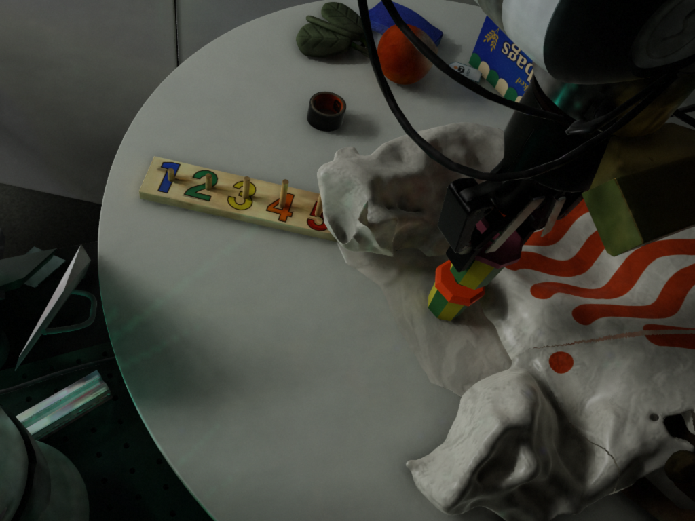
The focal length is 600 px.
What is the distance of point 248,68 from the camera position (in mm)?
790

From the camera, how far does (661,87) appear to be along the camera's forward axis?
0.305 metres

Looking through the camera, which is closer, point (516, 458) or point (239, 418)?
point (516, 458)

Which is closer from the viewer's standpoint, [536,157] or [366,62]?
[536,157]

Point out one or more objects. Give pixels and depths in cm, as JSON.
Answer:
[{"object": "wooden peg board", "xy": [237, 201], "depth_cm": 64.8}, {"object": "stuffed toy radish", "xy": [322, 45], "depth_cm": 82.3}]

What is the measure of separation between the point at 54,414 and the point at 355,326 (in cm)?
29.7

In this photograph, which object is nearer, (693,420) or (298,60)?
(693,420)

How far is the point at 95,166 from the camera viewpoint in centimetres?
174.6

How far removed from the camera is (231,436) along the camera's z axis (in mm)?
522

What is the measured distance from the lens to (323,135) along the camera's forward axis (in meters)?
0.748

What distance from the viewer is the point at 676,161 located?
1.072 ft

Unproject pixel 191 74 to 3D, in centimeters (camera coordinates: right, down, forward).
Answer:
(-20.0, -23.8, 76.3)

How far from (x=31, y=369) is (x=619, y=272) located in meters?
0.623

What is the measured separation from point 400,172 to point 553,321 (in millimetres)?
213

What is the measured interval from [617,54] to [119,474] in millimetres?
543

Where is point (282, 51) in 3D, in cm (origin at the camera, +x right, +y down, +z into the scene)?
(-9.0, -28.8, 82.2)

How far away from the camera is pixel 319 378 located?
56.8 cm

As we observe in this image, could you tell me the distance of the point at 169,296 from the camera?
1.918 ft
